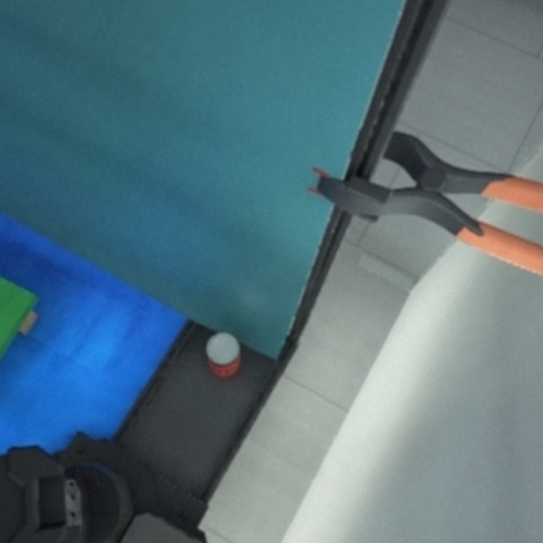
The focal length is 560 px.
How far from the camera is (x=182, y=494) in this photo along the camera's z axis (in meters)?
0.853

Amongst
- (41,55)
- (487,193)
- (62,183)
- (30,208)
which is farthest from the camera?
(30,208)

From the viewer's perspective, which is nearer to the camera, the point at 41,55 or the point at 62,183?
the point at 41,55

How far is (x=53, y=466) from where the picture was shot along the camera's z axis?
1.497 feet

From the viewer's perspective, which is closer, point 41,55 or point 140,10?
point 140,10

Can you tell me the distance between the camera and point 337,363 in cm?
172.8

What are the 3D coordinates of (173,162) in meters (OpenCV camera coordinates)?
(-0.099, -0.107, 0.566)

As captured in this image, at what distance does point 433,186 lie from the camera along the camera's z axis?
430mm

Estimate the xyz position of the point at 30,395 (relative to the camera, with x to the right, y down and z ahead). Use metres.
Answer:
(-0.419, 0.215, 0.926)

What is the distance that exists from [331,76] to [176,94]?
0.153 m

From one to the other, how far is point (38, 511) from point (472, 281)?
81.1cm

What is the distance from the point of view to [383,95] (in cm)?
37.0

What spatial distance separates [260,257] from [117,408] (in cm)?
44.1

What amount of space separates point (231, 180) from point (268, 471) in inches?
49.43

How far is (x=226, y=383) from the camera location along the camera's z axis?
957 mm

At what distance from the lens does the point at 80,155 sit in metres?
0.678

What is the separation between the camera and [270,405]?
1.668 meters

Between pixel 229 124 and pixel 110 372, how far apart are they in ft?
2.045

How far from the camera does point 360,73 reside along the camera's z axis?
34.4 centimetres

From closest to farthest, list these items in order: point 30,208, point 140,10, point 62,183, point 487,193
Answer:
point 140,10 < point 487,193 < point 62,183 < point 30,208

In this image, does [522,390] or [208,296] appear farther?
[208,296]

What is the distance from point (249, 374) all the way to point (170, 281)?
0.697 ft

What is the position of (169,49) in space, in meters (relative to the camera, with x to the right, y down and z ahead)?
(-0.074, -0.158, 0.414)
